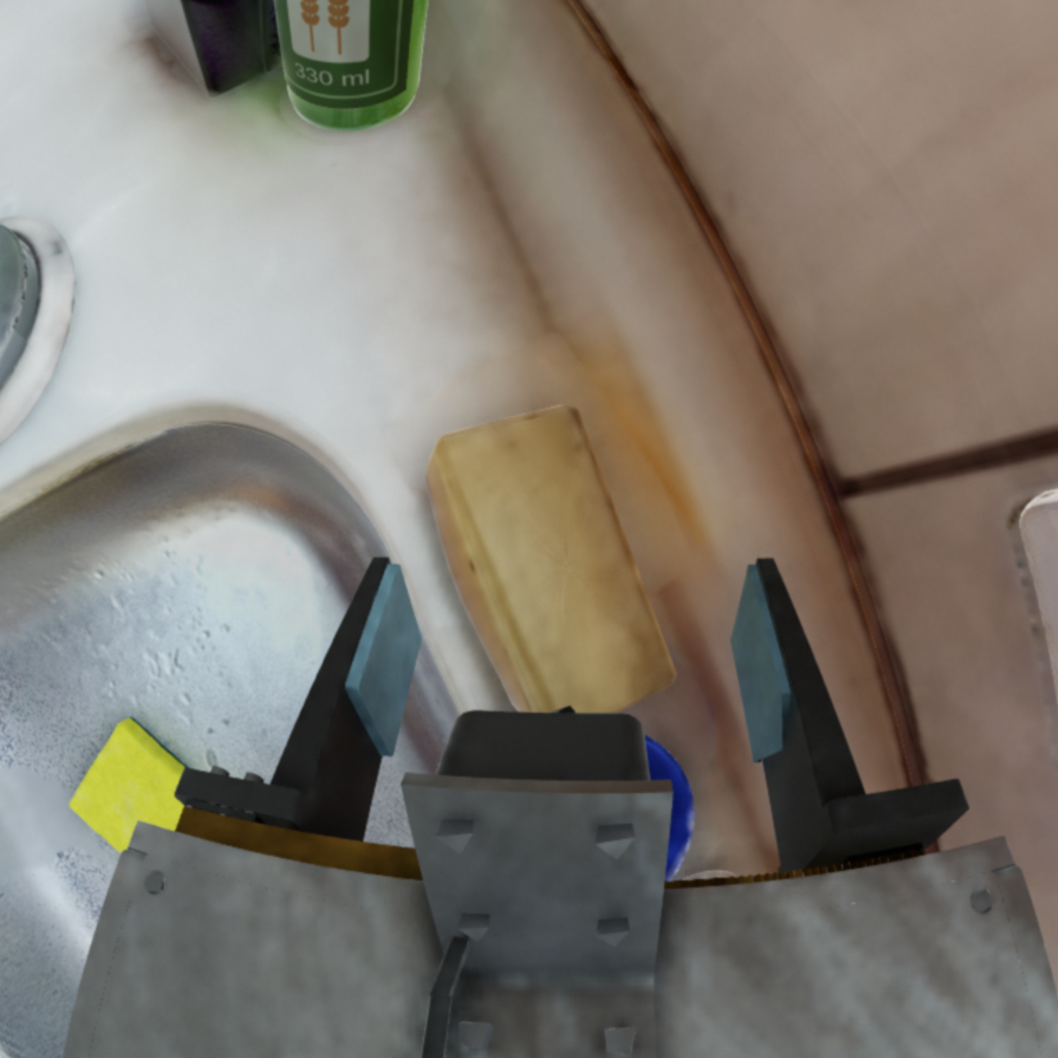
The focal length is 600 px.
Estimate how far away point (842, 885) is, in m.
0.072
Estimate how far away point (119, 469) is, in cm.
19.1
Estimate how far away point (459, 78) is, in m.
0.210
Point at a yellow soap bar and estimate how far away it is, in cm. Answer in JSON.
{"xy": [541, 588], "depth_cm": 16.6}
